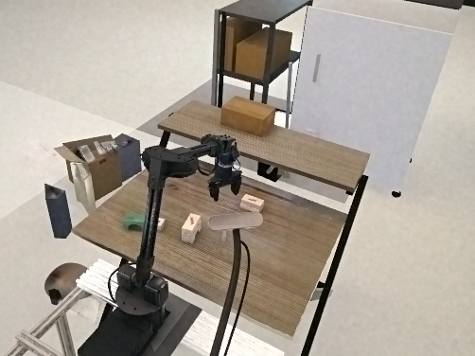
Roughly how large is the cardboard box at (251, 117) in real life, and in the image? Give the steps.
Physical span ≈ 17.7 cm
Opposite edges: (221, 108), (274, 124)
Span in pixels = √((274 - 221)² + (124 - 108)²) = 55 px
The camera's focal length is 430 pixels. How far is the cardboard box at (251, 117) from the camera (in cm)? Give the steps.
Distance from the camera = focal length × physical span / span in pixels = 430 × 17.7 / 55 = 138.4 cm
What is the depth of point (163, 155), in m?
0.813
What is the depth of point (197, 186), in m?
1.322
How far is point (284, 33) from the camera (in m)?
2.421
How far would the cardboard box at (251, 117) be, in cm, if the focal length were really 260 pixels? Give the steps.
Distance from the camera = focal length × physical span / span in pixels = 260 × 17.7 / 55 = 83.7 cm
